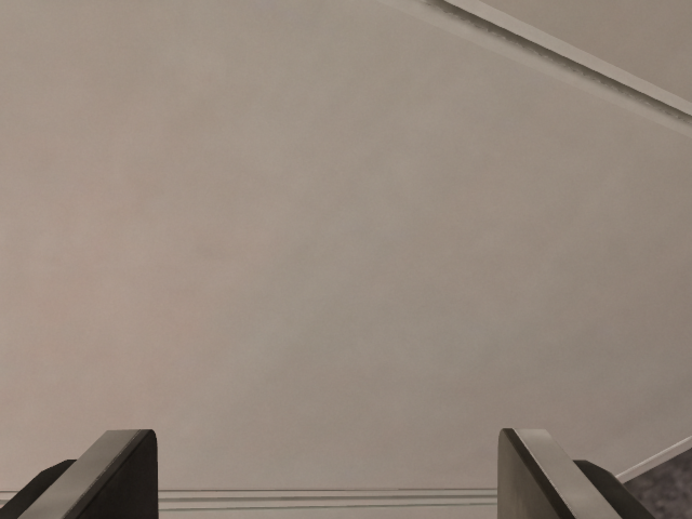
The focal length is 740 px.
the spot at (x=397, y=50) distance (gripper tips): 12in
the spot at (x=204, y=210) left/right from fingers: Left 3in
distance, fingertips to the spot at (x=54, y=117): 12in
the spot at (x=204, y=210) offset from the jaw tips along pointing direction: 14in
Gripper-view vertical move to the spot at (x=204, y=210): Up
